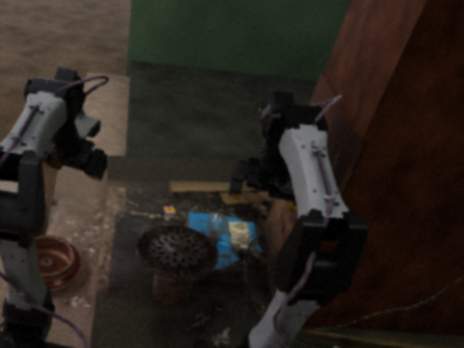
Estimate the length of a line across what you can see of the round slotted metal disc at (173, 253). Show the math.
Actual size ≈ 19.2 cm
Opposite edges: (136, 253), (219, 253)
Apparent size = 219 - 136 = 83 px
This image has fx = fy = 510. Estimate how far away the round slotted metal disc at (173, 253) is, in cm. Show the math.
Distance = focal length * actual size / apparent size = 510 * 19.2 / 83 = 118.0 cm
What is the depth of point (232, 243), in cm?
134.0
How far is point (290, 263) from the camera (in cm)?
69.6
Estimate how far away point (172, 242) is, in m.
1.163
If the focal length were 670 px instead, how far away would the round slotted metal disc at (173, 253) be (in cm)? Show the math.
Distance = focal length * actual size / apparent size = 670 * 19.2 / 83 = 155.0 cm
